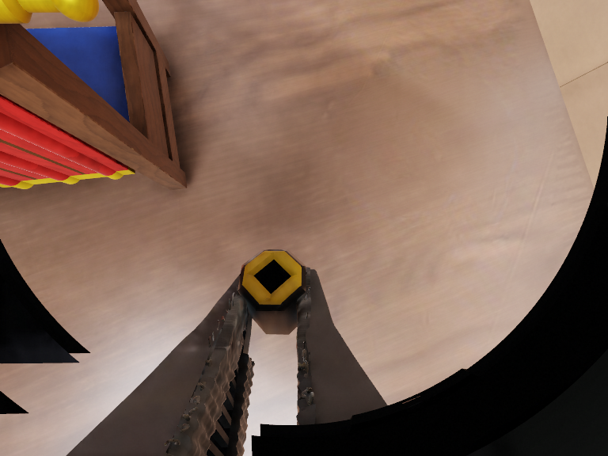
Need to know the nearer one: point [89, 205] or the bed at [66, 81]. the bed at [66, 81]
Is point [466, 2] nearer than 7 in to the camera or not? no
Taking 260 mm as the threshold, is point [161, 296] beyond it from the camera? no
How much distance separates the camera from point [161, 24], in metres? 0.200 m
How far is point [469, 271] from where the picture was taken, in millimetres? 229 mm
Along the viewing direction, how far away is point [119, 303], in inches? 7.3 in
